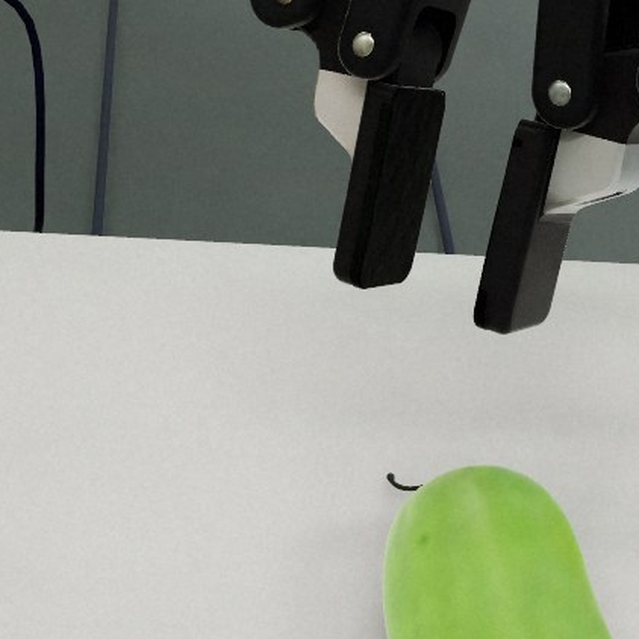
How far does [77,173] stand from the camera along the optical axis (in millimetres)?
1808

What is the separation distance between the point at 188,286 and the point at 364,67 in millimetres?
218

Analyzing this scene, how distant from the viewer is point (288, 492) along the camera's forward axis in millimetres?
436

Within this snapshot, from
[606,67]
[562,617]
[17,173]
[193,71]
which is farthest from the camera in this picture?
[193,71]

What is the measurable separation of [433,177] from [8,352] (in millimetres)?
1486

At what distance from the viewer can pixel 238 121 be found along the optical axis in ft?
6.400

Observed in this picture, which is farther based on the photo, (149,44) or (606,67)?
(149,44)

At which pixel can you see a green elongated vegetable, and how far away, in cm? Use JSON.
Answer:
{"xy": [512, 554], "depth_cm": 36.9}

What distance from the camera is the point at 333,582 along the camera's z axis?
1.361 ft

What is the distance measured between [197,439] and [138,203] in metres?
1.362

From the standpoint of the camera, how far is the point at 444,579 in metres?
0.367

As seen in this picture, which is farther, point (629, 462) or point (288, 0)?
point (629, 462)

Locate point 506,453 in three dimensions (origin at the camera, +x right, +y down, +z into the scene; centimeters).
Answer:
(5.5, 4.0, 46.4)

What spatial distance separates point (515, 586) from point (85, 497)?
12.4 cm

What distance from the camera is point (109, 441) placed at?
1.439 feet

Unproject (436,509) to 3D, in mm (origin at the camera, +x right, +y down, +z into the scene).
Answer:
(29, 46, 385)

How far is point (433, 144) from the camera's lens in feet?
1.002

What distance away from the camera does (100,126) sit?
1867 mm
